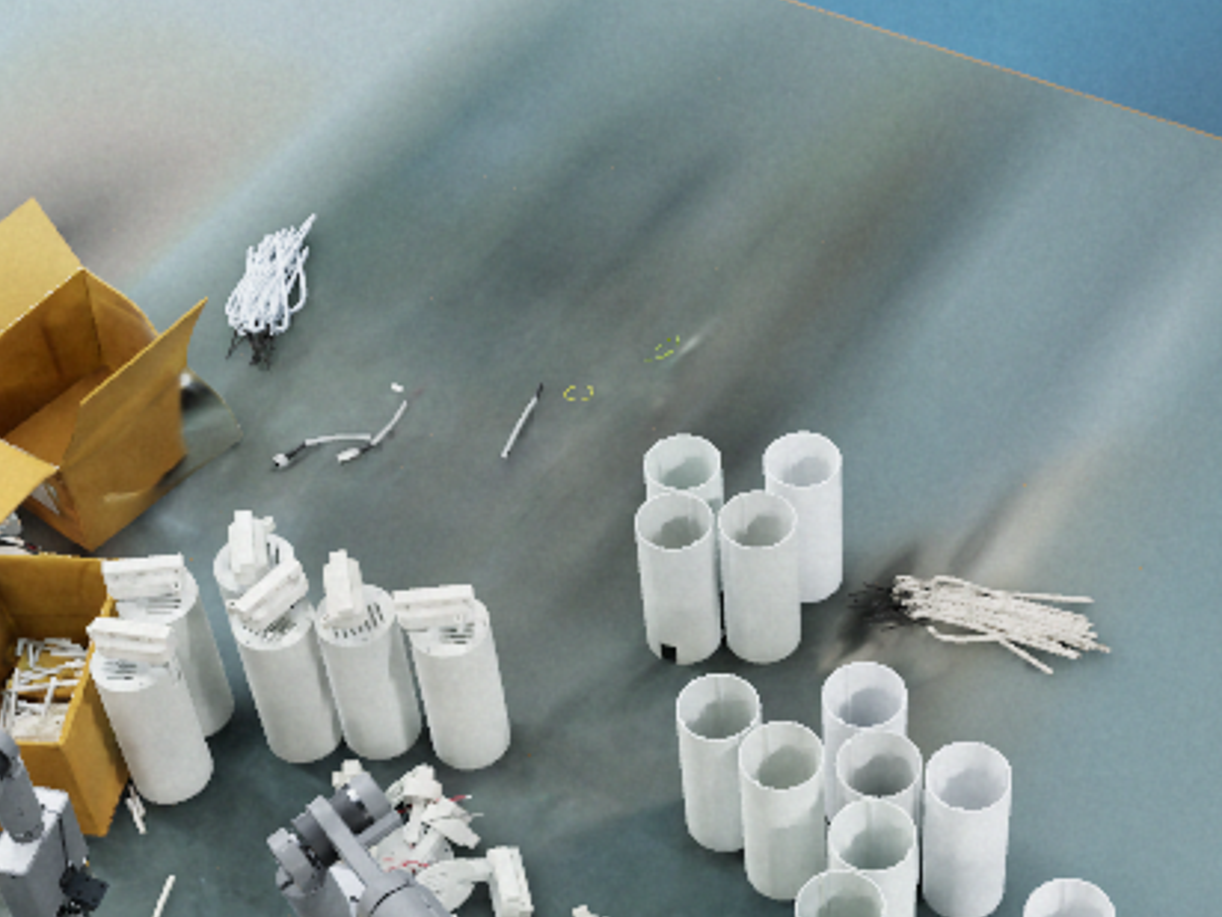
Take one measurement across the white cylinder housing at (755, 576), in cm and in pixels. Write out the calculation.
Physical span ≈ 8.0 cm
Endpoints: (723, 578), (797, 575)
Span in pixels = √((797 − 723)² + (578 − 575)²) = 74 px
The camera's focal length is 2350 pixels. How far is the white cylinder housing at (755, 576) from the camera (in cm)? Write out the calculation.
Distance = focal length × physical span / span in pixels = 2350 × 8.0 / 74 = 254.1 cm
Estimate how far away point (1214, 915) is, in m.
2.40
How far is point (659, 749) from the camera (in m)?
2.55
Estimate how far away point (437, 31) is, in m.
3.44
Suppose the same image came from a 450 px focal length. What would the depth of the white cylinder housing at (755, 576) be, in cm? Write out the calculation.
Distance = focal length × physical span / span in pixels = 450 × 8.0 / 74 = 48.6 cm
